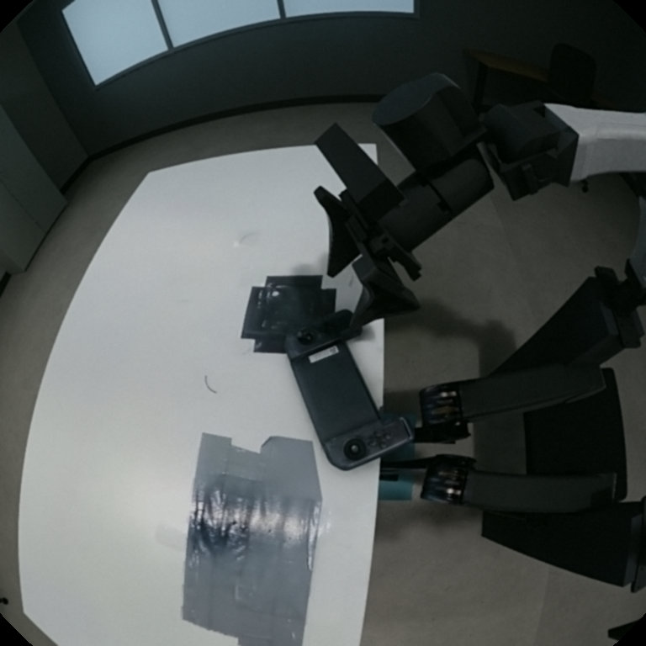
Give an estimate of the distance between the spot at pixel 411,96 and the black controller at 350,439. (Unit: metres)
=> 0.369 m
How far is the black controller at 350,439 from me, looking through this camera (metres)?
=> 0.361 m
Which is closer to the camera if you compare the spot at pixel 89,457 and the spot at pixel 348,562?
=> the spot at pixel 348,562
